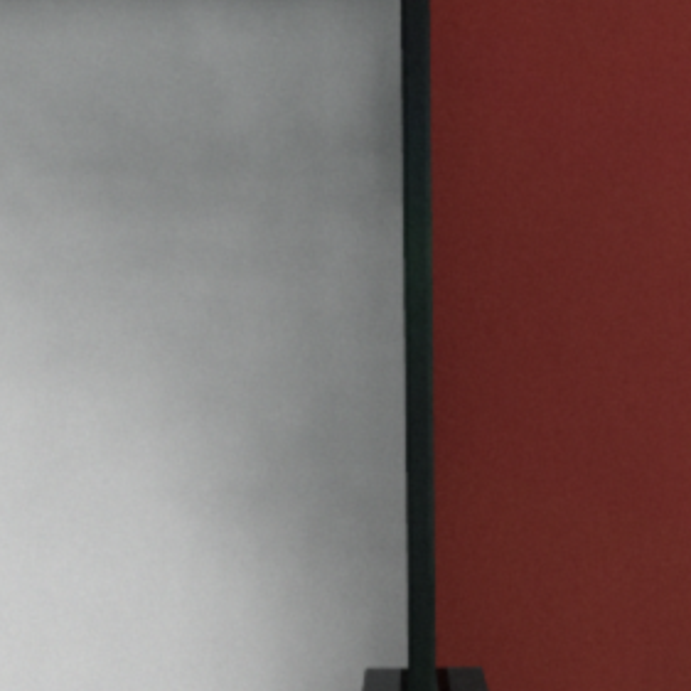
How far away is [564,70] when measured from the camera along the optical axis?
0.718 ft

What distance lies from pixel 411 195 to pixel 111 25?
0.304 feet

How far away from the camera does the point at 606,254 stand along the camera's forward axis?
0.22 metres

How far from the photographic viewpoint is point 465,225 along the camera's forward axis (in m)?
0.22

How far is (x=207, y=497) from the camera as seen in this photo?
0.18 meters

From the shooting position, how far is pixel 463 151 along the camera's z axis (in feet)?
0.72

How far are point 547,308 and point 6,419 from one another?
11.2 centimetres

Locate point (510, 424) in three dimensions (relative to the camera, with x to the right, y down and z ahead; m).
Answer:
(0.036, 0.017, 0.223)

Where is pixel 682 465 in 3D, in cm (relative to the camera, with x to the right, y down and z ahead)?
(7.4, 2.6, 22.1)

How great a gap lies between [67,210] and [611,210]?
112 millimetres

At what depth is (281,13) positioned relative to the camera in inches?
6.86

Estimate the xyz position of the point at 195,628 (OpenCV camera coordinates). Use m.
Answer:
(-0.026, 0.050, 0.181)

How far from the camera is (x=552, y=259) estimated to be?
22.1cm

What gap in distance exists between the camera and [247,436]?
0.18 m

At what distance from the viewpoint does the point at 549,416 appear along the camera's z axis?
0.22 m

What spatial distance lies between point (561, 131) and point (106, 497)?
0.394 ft

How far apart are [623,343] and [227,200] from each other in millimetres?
94
